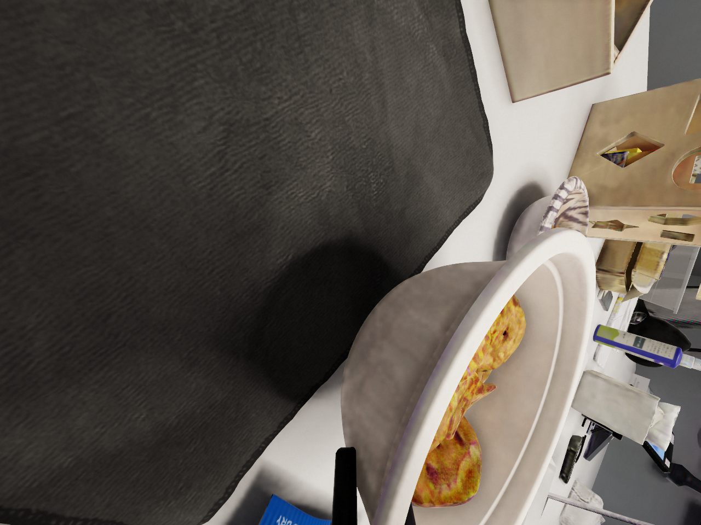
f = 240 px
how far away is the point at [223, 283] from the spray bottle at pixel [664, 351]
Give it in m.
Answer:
Around 0.923 m.
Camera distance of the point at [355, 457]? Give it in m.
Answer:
Around 0.078 m.
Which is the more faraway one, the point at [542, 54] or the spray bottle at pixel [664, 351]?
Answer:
The spray bottle at pixel [664, 351].
